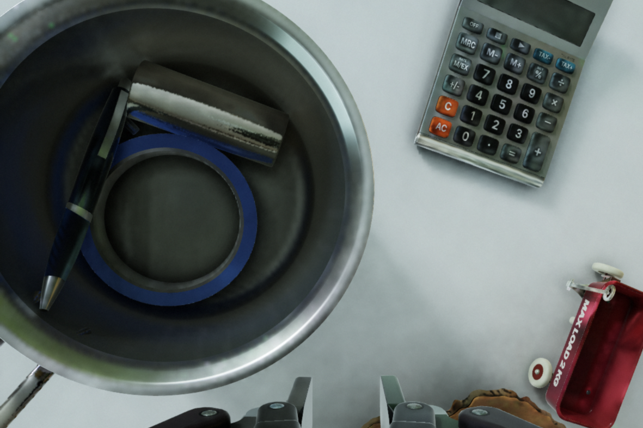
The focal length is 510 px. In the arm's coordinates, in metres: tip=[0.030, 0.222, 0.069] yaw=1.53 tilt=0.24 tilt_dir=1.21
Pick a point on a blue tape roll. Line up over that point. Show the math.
Blue tape roll: at (106, 266)
Spot straight below the gripper: (297, 317)
Gap right in the image ≈ -0.107 m
Gap up in the image ≈ 0.043 m
Image right, in the arm's axes = (cos(yaw), sin(yaw)) = (cos(1.53), sin(1.53)) = (0.041, 0.999)
Image up, in the arm's axes = (-sin(yaw), cos(yaw)) = (-0.999, 0.041)
Move = gap right × image right + gap up × image up = -0.107 × (0.041, 0.999) + 0.043 × (-0.999, 0.041) = (-0.047, -0.105) m
New position = tip + move = (0.030, 0.222) + (-0.047, -0.105) = (-0.017, 0.117) m
Distance to move = √((-0.047)² + (-0.105)²) = 0.115 m
Lined up before moving (within 0.02 m)? 0.115 ≥ 0.02, so no
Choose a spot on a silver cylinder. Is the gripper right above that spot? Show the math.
Silver cylinder: at (193, 110)
Spot straight below the gripper: (297, 317)
Gap right in the image ≈ -0.060 m
Gap up in the image ≈ 0.126 m
Image right, in the arm's axes = (cos(yaw), sin(yaw)) = (cos(1.53), sin(1.53)) = (0.041, 0.999)
Image up, in the arm's axes = (-sin(yaw), cos(yaw)) = (-0.999, 0.041)
Move = gap right × image right + gap up × image up = -0.060 × (0.041, 0.999) + 0.126 × (-0.999, 0.041) = (-0.128, -0.055) m
New position = tip + move = (0.030, 0.222) + (-0.128, -0.055) = (-0.098, 0.167) m
Distance to move = √((-0.128)² + (-0.055)²) = 0.139 m
Lined up (within 0.02 m)? 0.139 ≥ 0.02, so no
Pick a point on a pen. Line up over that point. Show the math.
Pen: at (72, 239)
Spot straight below the gripper: (297, 317)
Gap right in the image ≈ -0.112 m
Gap up in the image ≈ 0.061 m
Image right, in the arm's axes = (cos(yaw), sin(yaw)) = (cos(1.53), sin(1.53)) = (0.041, 0.999)
Image up, in the arm's axes = (-sin(yaw), cos(yaw)) = (-0.999, 0.041)
Move = gap right × image right + gap up × image up = -0.112 × (0.041, 0.999) + 0.061 × (-0.999, 0.041) = (-0.066, -0.109) m
New position = tip + move = (0.030, 0.222) + (-0.066, -0.109) = (-0.036, 0.113) m
Distance to move = √((-0.066)² + (-0.109)²) = 0.127 m
Lined up before moving (within 0.02 m)? 0.127 ≥ 0.02, so no
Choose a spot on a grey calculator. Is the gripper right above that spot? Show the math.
Grey calculator: at (487, 101)
Spot straight below the gripper: (297, 317)
Gap right in the image ≈ 0.126 m
Gap up in the image ≈ 0.143 m
Image right, in the arm's axes = (cos(yaw), sin(yaw)) = (cos(1.53), sin(1.53)) = (0.041, 0.999)
Image up, in the arm's axes = (-sin(yaw), cos(yaw)) = (-0.999, 0.041)
Move = gap right × image right + gap up × image up = 0.126 × (0.041, 0.999) + 0.143 × (-0.999, 0.041) = (-0.138, 0.132) m
New position = tip + move = (0.030, 0.222) + (-0.138, 0.132) = (-0.108, 0.354) m
Distance to move = √((-0.138)² + 0.132²) = 0.191 m
Lined up (within 0.02 m)? 0.191 ≥ 0.02, so no
